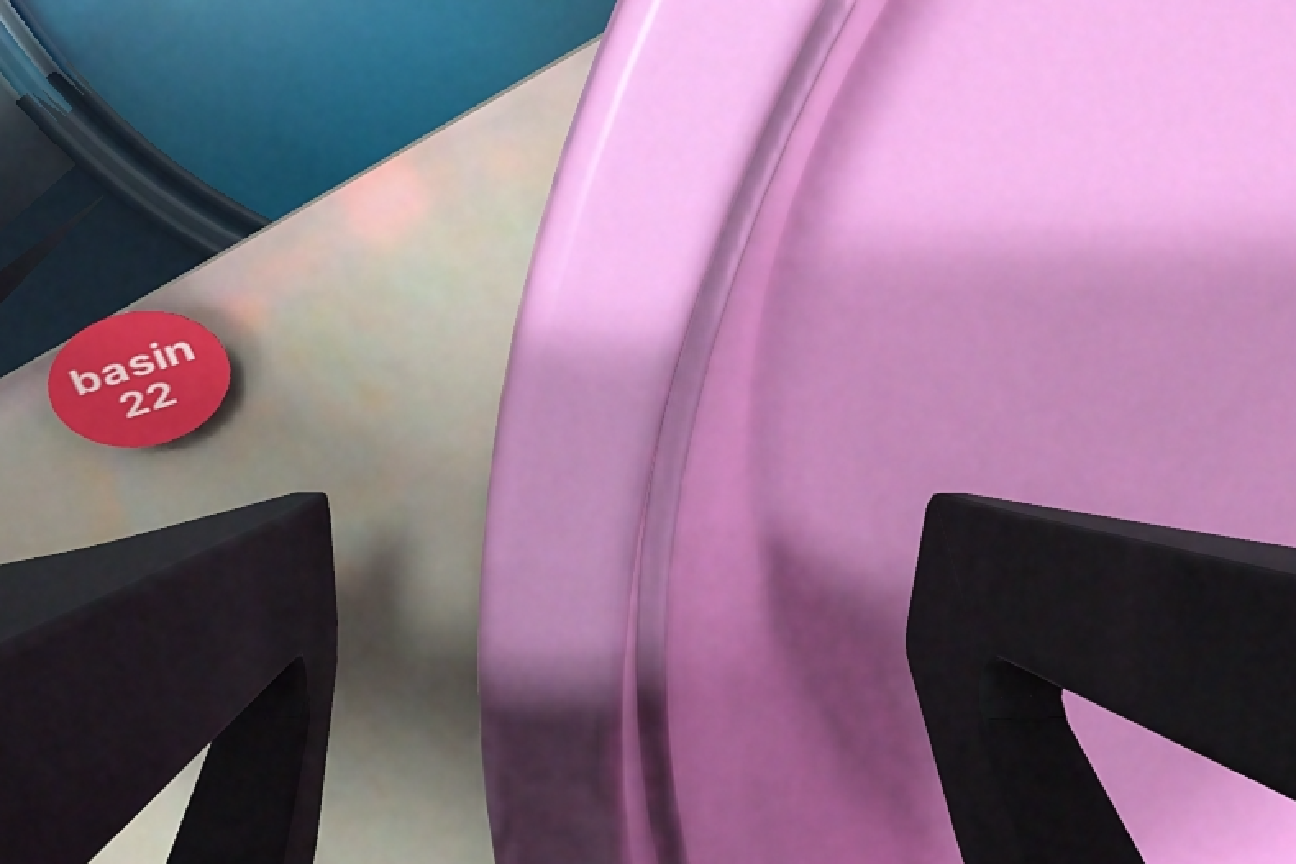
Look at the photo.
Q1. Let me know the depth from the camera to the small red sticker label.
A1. 16.0 centimetres.

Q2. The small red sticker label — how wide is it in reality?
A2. 2.4 centimetres.

